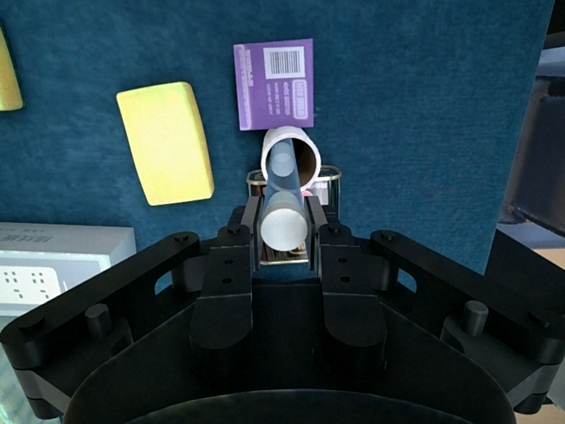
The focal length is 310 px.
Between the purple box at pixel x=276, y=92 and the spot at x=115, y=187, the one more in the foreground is the purple box at pixel x=276, y=92.
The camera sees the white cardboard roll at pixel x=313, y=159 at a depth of 26.1 cm.
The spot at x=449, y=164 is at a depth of 34.4 cm.
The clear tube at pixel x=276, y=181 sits 16.8 cm from the camera.
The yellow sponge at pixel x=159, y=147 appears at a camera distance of 29.2 cm.
